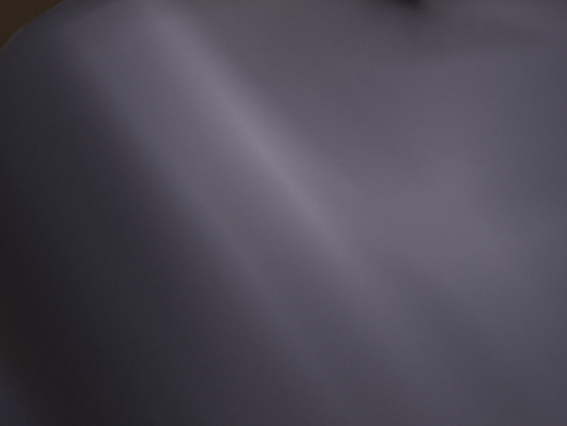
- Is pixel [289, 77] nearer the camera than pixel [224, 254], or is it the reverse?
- Pixel [224, 254].
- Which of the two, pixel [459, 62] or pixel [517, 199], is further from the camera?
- Pixel [459, 62].
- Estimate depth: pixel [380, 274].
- 9.3 cm.
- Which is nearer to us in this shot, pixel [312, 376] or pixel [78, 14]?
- Pixel [312, 376].
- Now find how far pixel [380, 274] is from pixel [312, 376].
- 1.2 cm.
